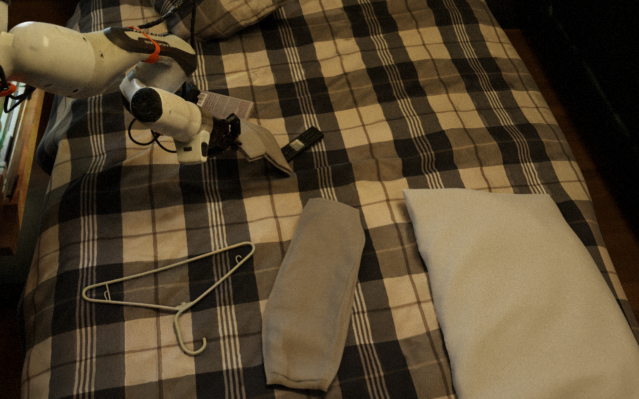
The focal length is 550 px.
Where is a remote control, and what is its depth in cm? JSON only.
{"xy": [298, 148], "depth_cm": 159.1}
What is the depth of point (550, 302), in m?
1.303
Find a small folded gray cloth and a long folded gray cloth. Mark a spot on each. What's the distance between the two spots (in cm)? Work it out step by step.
Small folded gray cloth: pixel (259, 146), depth ≈ 141.4 cm
Long folded gray cloth: pixel (308, 300), depth ≈ 132.0 cm
Offset across the image ≈ 39.7 cm
Depth offset = 141.4 − 132.0 = 9.4 cm
Straight-line distance = √(offset across the image² + depth offset²) = √(39.7² + 9.4²) = 40.8 cm
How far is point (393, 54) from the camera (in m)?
1.870
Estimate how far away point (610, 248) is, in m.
2.314
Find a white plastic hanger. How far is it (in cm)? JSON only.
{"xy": [178, 308], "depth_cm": 127.4}
